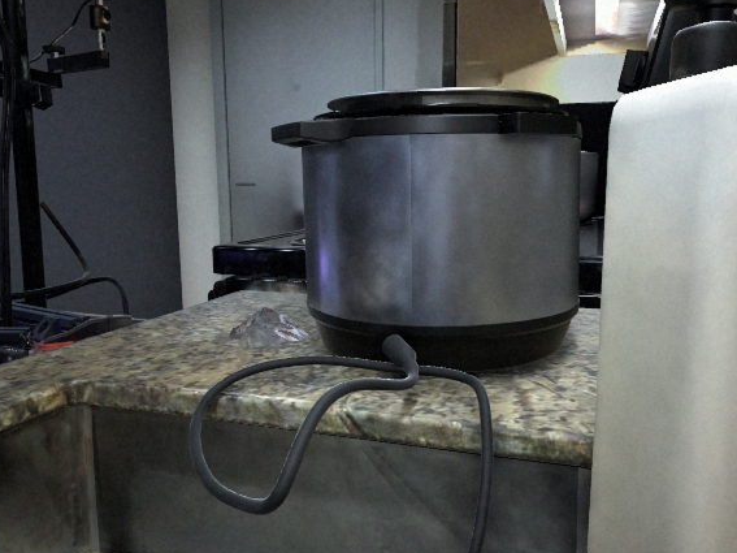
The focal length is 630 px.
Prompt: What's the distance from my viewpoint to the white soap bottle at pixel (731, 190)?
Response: 6.8 in

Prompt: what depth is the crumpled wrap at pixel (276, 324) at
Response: 23.3 in

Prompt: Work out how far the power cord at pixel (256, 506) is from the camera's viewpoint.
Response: 11.2 in

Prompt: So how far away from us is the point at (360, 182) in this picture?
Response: 17.7 in

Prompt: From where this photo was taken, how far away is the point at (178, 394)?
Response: 17.9 in

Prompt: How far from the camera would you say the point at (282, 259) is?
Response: 33.8 in

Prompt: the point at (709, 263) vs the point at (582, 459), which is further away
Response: the point at (582, 459)

